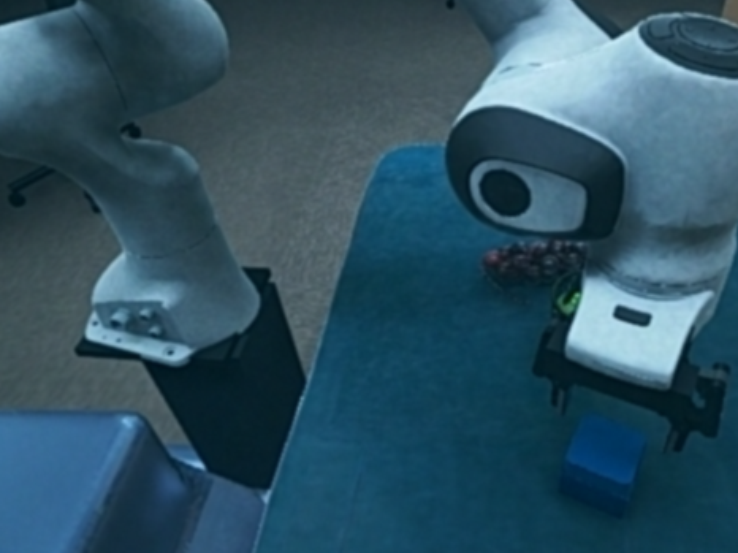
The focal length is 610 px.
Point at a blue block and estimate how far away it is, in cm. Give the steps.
Position in the image: (582, 479)
Opposite edges: (588, 505), (616, 421)
Span in pixels = √((616 - 588)² + (505 - 421)²) = 89 px
Real span ≈ 8.4 cm
Distance = focal length × real span / span in pixels = 610 × 8.4 / 89 = 57.6 cm
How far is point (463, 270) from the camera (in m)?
0.84
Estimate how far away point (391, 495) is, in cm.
60.1
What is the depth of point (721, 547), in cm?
54.1
